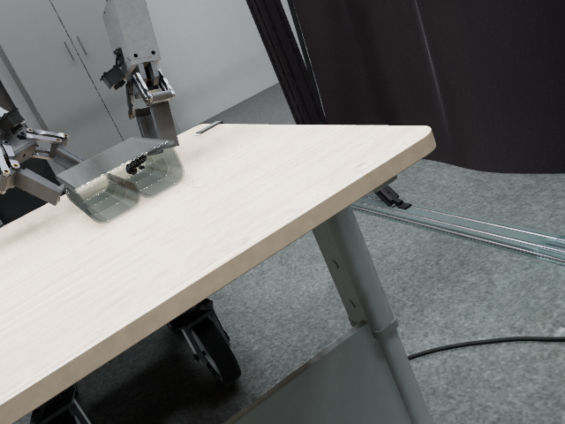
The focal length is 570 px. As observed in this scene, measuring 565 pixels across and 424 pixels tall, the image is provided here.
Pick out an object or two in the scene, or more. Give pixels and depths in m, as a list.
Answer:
- clear plastic organizer box (105, 194): 0.626 m

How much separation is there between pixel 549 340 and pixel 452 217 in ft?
1.953

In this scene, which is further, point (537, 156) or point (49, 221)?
point (537, 156)

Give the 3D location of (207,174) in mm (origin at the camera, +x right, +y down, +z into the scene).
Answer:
(-88, -44, 657)

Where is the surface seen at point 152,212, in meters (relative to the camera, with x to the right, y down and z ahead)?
(-0.140, 0.000, 0.603)

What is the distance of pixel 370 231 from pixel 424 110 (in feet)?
1.861

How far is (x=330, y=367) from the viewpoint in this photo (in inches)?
26.69

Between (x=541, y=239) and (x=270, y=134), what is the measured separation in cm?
92.9

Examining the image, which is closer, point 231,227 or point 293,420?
point 231,227

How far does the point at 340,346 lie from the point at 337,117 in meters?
1.918

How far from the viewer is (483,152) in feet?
6.081

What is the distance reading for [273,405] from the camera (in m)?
0.646

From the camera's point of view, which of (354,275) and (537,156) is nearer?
(354,275)

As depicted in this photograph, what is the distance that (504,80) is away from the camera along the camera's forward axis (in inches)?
66.36

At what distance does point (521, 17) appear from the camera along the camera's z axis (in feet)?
5.114

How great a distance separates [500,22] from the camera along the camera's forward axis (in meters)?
1.616

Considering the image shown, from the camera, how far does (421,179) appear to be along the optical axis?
2017 millimetres

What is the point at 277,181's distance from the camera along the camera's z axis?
527 mm
